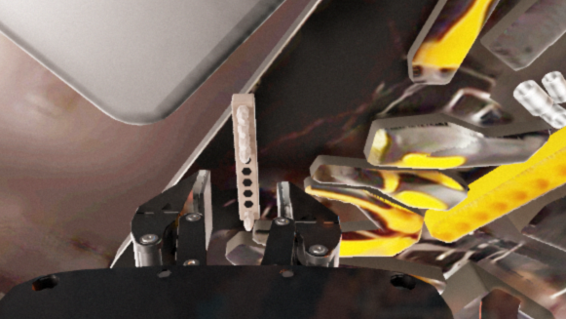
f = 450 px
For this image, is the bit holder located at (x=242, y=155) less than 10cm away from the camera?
No
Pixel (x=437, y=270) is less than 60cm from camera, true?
Yes
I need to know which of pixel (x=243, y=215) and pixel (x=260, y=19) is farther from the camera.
I'd go with pixel (x=260, y=19).
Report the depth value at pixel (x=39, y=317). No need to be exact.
It's roughly 7cm from the lens.
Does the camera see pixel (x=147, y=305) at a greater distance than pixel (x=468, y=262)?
No
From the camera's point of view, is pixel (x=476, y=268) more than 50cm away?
No
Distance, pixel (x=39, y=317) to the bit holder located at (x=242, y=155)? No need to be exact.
Straight line: 17cm.
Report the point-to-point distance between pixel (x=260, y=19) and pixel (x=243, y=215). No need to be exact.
I'd say 33cm.
